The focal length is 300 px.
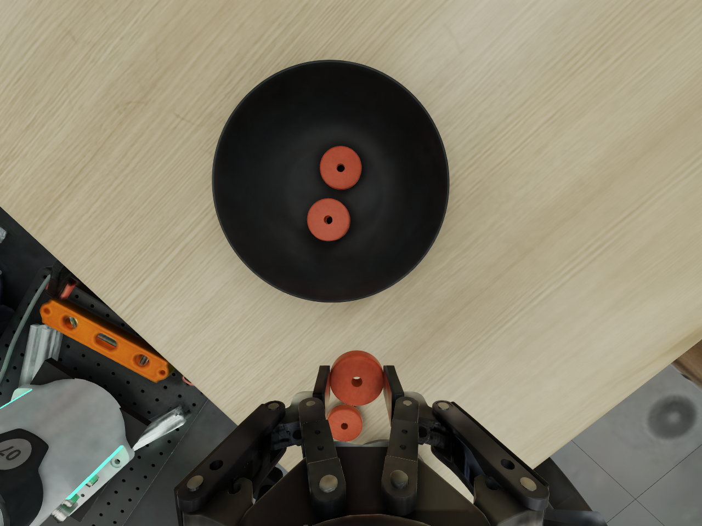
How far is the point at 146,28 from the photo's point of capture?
10.27 inches

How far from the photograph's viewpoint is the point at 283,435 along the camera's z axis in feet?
0.494

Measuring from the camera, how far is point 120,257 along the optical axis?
11.40 inches

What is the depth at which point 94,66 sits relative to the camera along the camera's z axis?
0.266 meters

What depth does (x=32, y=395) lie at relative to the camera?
1.294 feet

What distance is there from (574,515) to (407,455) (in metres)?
0.597

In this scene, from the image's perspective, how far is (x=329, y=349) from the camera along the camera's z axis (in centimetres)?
30.0

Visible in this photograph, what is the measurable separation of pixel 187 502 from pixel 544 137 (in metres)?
0.349

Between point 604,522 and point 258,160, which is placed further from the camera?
point 604,522

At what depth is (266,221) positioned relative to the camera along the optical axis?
26.7 cm

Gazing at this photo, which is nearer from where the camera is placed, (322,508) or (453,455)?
(322,508)

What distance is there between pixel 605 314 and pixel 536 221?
119 mm

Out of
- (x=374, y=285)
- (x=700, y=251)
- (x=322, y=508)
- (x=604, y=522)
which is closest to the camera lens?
(x=322, y=508)

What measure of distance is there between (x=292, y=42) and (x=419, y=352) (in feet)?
1.024

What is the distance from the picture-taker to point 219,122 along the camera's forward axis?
271 mm

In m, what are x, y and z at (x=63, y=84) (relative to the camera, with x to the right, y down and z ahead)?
(-0.260, -0.162, 0.268)

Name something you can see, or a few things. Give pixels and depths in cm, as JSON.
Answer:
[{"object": "spirit level", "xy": [61, 315], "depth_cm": 41.8}, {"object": "red ring", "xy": [367, 391], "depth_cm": 19.9}]

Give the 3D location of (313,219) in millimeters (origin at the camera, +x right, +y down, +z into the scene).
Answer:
(-33, -38, 259)
